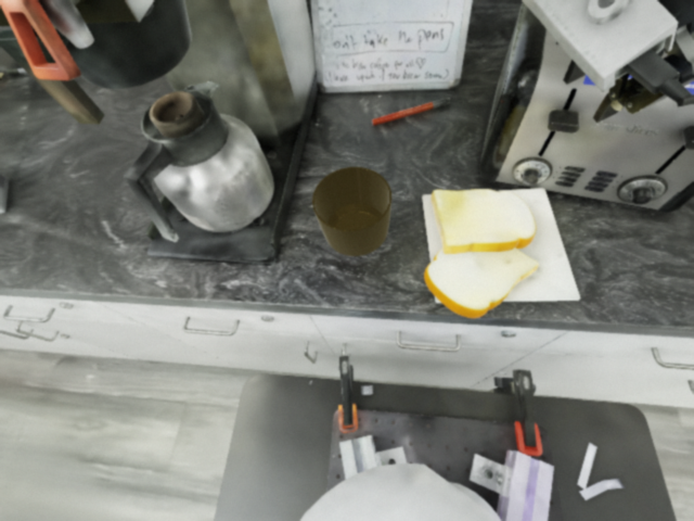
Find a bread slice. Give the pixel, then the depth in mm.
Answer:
(478, 207), 481 mm

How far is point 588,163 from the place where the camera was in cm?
45.3

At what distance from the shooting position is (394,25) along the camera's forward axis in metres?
0.606

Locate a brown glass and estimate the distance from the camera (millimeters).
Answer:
(360, 197), 527 millimeters

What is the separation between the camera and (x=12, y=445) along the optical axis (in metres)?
1.273

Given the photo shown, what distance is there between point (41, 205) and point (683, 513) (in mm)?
1819

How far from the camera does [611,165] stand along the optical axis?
44.5 centimetres

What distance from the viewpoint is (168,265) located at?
540 millimetres

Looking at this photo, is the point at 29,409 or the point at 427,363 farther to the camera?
the point at 29,409

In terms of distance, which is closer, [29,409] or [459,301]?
[459,301]

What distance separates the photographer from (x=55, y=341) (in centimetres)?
106.8

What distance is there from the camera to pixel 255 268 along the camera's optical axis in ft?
1.708

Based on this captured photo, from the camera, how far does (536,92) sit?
39.9cm

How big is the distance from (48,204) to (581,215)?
927mm

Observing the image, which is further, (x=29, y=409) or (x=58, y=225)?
(x=29, y=409)

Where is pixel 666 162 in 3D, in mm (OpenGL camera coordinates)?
(397, 122, -416)

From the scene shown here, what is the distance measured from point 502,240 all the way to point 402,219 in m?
0.152

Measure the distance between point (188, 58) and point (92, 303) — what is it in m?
0.462

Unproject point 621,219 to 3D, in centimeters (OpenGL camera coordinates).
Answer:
(40.6, 6.0, -49.5)

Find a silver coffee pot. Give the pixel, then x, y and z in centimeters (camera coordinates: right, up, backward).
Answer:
(208, 164), at (-18.7, 13.0, -45.2)
